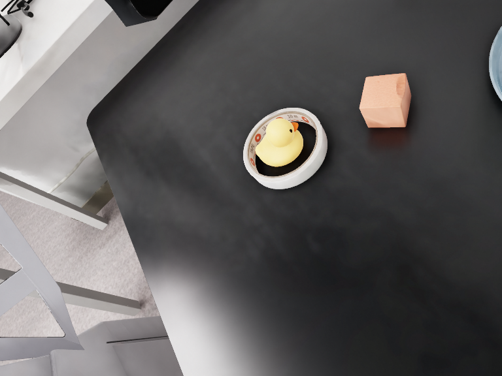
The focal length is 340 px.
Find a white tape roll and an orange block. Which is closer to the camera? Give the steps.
White tape roll: pixel (285, 181), depth ≈ 32.9 cm
Orange block: pixel (392, 102), depth ≈ 28.8 cm
Comparison: 28.8 < 32.9
Closer to the camera: orange block
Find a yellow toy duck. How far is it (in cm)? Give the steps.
Location: (278, 147)
Edges: (269, 165), (292, 122)
Size in the image = sqrt((292 - 269)^2 + (165 - 122)^2) = 49 px
Real size ≈ 5.0 cm
Distance from the camera = focal length * real size / size in the image = 340 * 5.0 / 49 = 34.7 cm
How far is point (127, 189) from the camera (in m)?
0.470
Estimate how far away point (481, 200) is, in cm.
25.5
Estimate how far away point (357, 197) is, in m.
0.303
